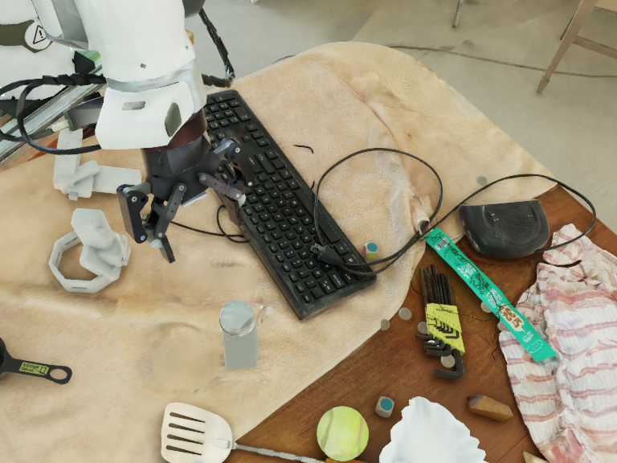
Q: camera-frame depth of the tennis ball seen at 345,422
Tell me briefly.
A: Roughly 0.714 metres.
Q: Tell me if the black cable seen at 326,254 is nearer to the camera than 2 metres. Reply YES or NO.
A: YES
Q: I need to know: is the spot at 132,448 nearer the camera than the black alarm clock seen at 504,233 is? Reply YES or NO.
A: YES
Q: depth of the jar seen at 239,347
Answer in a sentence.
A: It's roughly 0.741 metres from the lens.
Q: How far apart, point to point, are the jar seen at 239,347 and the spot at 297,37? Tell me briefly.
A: Straight line: 1.943 metres.
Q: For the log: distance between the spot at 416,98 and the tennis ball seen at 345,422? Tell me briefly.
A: Close to 0.663 metres.
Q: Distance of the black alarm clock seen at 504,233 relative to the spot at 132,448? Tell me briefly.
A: roughly 0.611 metres
